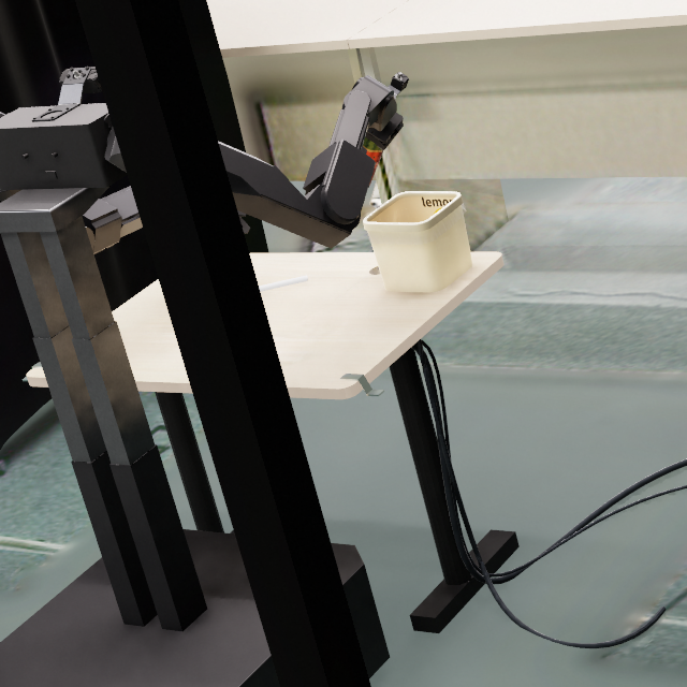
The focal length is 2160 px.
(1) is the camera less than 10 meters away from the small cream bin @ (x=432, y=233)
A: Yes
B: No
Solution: A
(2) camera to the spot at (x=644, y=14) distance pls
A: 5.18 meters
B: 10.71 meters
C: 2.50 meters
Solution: A
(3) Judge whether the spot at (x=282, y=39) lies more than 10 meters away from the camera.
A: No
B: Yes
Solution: A
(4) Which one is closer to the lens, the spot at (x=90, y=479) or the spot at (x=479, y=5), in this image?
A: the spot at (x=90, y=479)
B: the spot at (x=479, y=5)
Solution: A
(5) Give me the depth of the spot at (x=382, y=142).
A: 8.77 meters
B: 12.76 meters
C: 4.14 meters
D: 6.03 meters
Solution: C
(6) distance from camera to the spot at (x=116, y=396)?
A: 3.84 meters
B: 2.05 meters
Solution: A
